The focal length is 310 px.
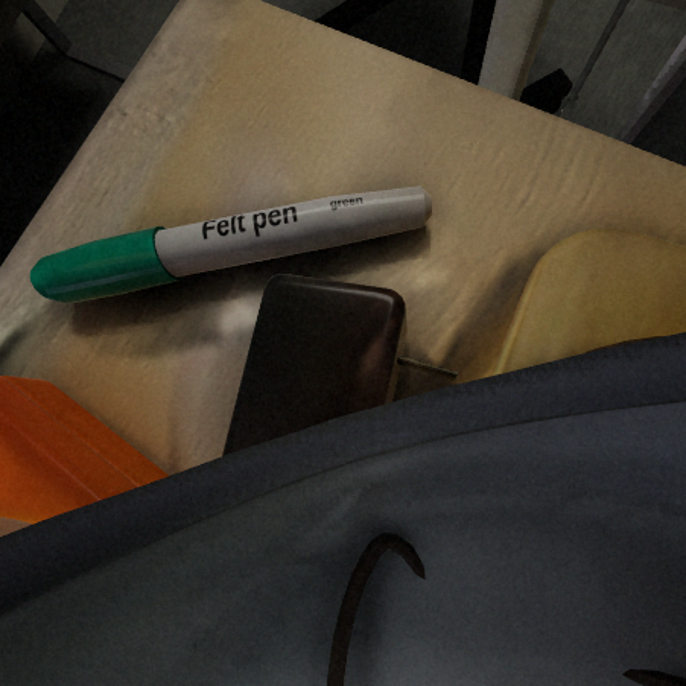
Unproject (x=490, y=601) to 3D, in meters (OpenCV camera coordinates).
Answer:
(0.030, 0.053, 0.056)

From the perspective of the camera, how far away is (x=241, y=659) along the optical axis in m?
0.059

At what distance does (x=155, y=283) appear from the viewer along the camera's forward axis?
0.371ft

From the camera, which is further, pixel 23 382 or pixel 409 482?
pixel 23 382

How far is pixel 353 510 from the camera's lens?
2.20 inches

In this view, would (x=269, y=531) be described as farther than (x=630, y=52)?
No

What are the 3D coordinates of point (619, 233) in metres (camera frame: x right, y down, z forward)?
(0.071, -0.026, 0.088)

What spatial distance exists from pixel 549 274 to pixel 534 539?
6.6 cm

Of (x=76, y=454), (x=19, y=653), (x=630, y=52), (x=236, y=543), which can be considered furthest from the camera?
(x=630, y=52)

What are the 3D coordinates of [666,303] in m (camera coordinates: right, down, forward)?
(0.079, -0.007, 0.081)

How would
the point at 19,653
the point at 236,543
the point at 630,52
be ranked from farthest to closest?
the point at 630,52 > the point at 236,543 > the point at 19,653

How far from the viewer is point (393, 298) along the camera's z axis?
0.251ft

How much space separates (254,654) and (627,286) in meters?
0.126

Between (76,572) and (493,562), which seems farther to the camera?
(493,562)

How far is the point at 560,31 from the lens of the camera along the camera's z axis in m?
1.225

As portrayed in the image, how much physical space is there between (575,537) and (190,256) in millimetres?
124

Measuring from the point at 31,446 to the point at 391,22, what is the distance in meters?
1.759

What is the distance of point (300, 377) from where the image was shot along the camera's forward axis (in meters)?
0.076

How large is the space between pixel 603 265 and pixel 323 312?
0.240ft

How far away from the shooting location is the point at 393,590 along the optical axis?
0.059m

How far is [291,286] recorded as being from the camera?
0.274ft

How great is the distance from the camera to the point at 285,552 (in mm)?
56

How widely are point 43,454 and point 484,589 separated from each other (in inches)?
4.50
